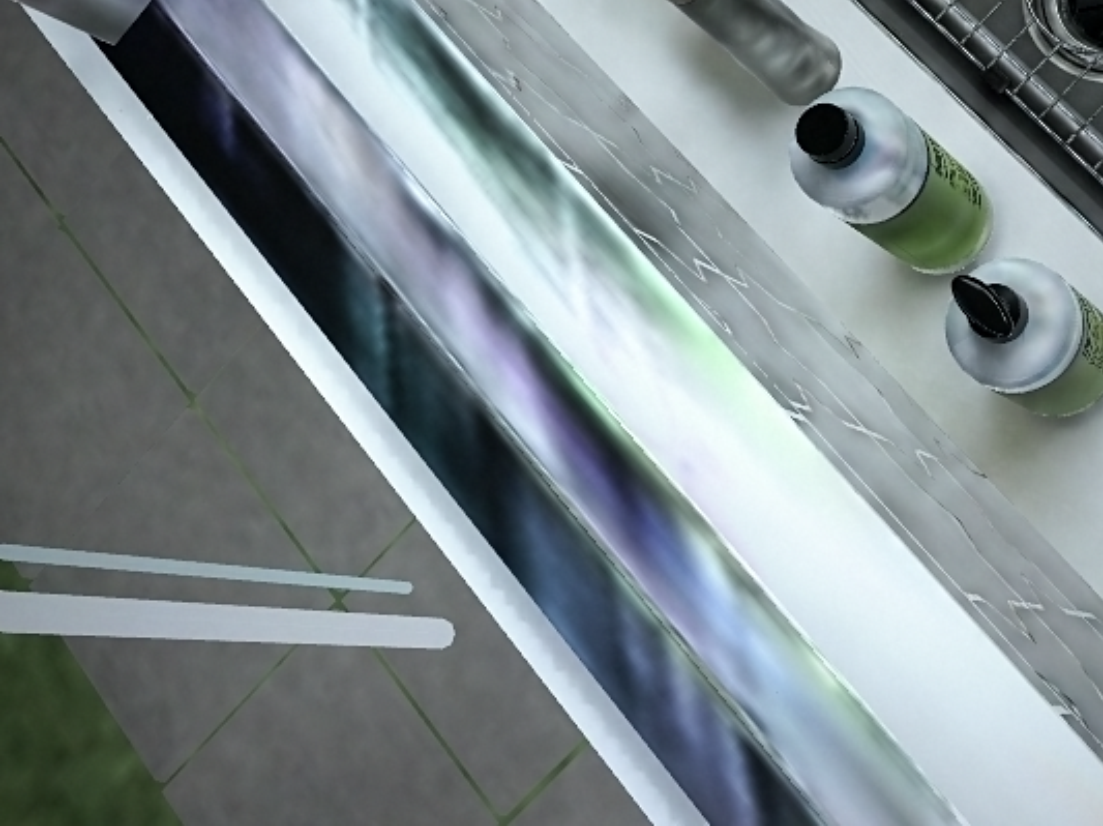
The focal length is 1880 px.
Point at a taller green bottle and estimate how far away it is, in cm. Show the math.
Position in the image: (926, 205)
Endpoints: (857, 231), (927, 134)
Size in pixels = √((927 - 857)² + (231 - 134)²) = 120 px
True size ≈ 6.1 cm
Distance from the camera = focal length · true size / size in pixels = 1880 · 6.1 / 120 = 95.6 cm
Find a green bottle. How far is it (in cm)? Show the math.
Position in the image: (1039, 371)
Endpoints: (994, 391), (1071, 288)
Size in pixels = √((1071 - 994)² + (391 - 288)²) = 129 px
True size ≈ 6.3 cm
Distance from the camera = focal length · true size / size in pixels = 1880 · 6.3 / 129 = 91.8 cm
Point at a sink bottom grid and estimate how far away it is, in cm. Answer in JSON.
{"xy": [1000, 83], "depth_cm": 130.2}
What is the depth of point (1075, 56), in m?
1.320
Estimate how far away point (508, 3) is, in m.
1.085
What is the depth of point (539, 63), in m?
0.986
